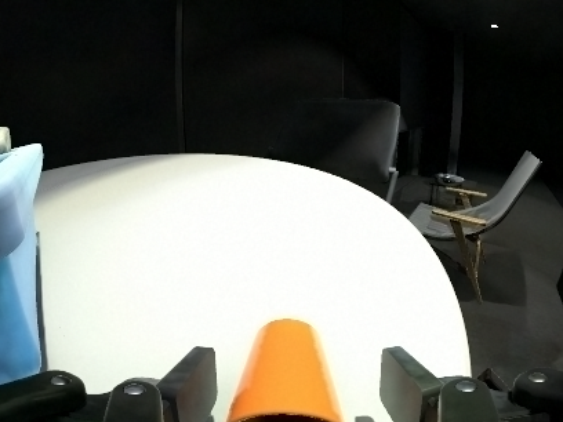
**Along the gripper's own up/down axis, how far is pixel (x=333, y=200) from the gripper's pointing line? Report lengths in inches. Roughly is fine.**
up: 4 inches

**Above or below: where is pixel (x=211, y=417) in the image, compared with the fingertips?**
below

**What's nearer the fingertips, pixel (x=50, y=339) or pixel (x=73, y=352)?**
pixel (x=73, y=352)

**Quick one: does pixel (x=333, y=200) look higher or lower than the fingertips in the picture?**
higher

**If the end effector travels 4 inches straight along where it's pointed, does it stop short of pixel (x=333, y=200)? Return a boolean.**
true

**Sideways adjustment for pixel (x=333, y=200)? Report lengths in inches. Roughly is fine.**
right: 2 inches

